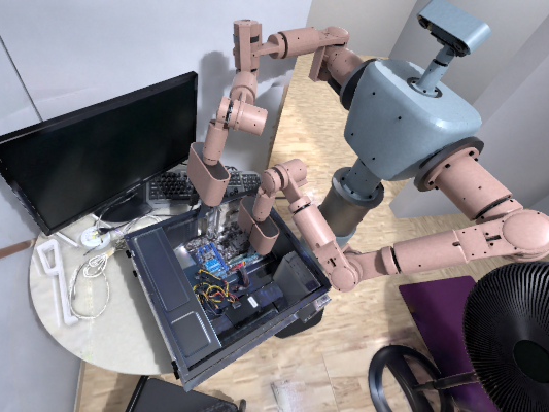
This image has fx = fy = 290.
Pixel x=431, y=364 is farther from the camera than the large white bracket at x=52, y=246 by 0.826 metres.
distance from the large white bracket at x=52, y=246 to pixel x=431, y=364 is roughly 1.936 metres
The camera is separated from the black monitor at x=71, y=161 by 0.714 metres.
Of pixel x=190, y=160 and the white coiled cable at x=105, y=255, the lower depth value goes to pixel x=190, y=160.
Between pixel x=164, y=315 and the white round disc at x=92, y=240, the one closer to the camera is pixel x=164, y=315.
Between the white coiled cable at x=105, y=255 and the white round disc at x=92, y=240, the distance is 0.072 metres.
